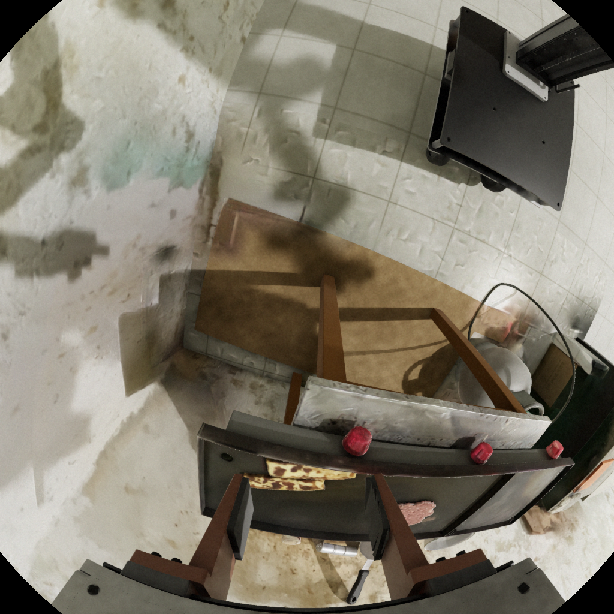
In this photo, does the black handled metal spatula at pixel <357, 589> lie less than 30 cm from the point the shot was taken from? (Y/N)
N
Can you tell how far the browned yellow cheese slice at pixel <263, 481> is from the camera?
36.8 cm
What is the distance between the camera and the surface at <141, 370>?
85.1 cm
farther from camera: the surface at <444, 536> or the gas hose at pixel <568, 400>?
the gas hose at pixel <568, 400>
Could you check if the surface at <499, 427> is closer to the camera than 17 cm? (Y/N)
N
